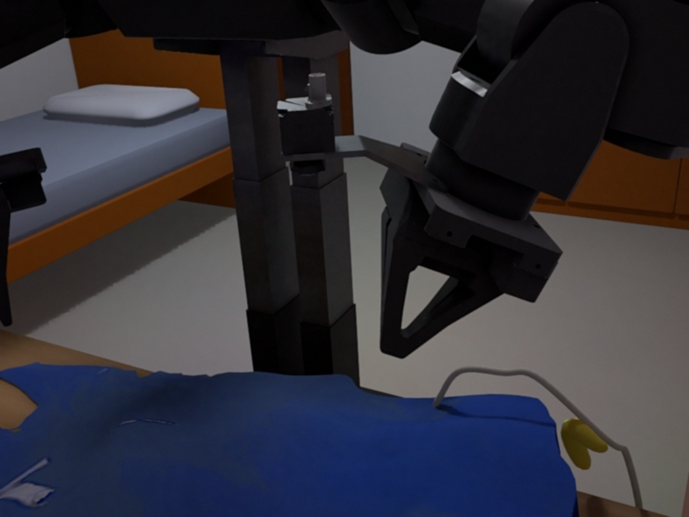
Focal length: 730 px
Q1. Going by depth from the camera, is the white cord @ (576, 446) the nearer one relative to the spot at (286, 268)? (Y/N)
A1. Y

Q2. Can you see whether the spot at (604, 448) or the spot at (366, 15) is farther from the camera?
A2. spot at (366, 15)

Q3. Judging from the image, how far is the spot at (282, 508) from the white cord @ (576, 446) (millimeters)? Number only.
A3. 204

Q4. Can you tell me whether the spot at (509, 131) or the spot at (43, 479) is closer to the camera?
A4. spot at (509, 131)

Q5. What depth does the camera see the spot at (282, 508) at (millimeters)? Number only.
A5. 426

Q6. Straight-line distance, the spot at (604, 448) to the spot at (43, 479) (millimeters)? Number only.
A6. 386

Q7. Distance between the spot at (570, 13) and the spot at (366, 15) please
(Unit: millimeters) Number only.
A7. 411

